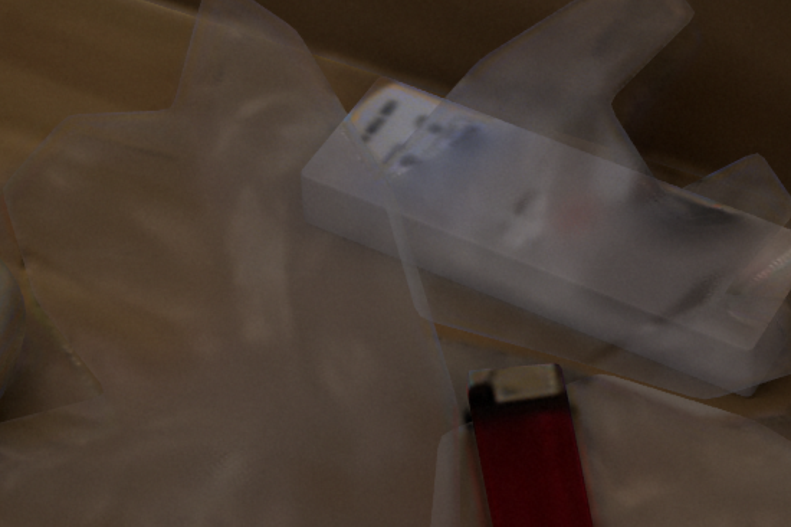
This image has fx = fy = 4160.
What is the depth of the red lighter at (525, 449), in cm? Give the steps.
Real size ≈ 2.1 cm
Edge pixels: (480, 458), (576, 439)
Size in the image = √((576 − 480)² + (458 − 439)²) = 98 px
Depth = focal length × real size ÷ size in the image = 4160 × 2.1 ÷ 98 = 89.1 cm
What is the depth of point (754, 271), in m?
0.931
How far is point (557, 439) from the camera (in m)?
0.903
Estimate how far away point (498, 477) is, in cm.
89.6
